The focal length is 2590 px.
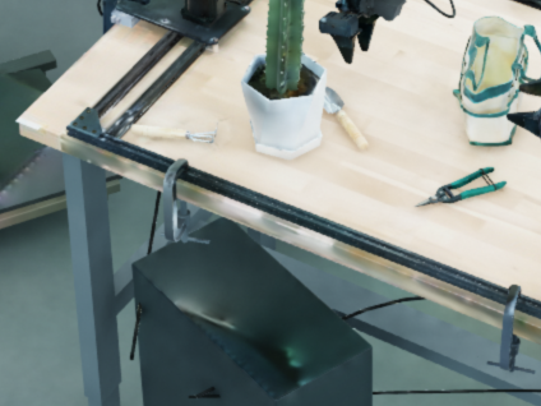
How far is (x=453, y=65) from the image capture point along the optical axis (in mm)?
4640

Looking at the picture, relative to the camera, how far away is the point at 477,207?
4.357m

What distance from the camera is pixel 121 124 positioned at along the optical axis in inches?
177.23

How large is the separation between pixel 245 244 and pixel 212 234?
69 millimetres

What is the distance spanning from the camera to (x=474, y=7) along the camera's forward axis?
4.768 meters

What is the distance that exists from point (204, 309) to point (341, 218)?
0.471 meters

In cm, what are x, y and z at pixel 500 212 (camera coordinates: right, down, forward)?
(38.7, 1.6, 434.7)

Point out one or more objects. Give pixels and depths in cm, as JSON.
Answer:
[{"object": "hand trowel", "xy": [336, 104], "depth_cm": 455.7}, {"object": "green cactus", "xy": [282, 63], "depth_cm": 435.1}, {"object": "hand rake", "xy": [143, 128], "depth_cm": 449.8}, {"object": "pruning shears", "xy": [490, 189], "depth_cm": 437.6}, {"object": "white plant pot", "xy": [295, 120], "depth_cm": 439.9}]

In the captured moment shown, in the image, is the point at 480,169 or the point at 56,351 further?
the point at 56,351

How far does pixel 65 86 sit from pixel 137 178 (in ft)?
0.846

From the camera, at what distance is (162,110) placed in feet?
14.961

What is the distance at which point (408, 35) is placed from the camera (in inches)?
185.37

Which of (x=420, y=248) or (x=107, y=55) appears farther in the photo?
(x=107, y=55)

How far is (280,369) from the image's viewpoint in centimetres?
459.5

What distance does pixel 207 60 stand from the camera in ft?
15.296

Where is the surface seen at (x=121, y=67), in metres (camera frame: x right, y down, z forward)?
(-0.267, -0.244, 4.652)

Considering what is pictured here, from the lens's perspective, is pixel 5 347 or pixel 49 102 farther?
pixel 5 347

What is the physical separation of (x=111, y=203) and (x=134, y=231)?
0.349 ft
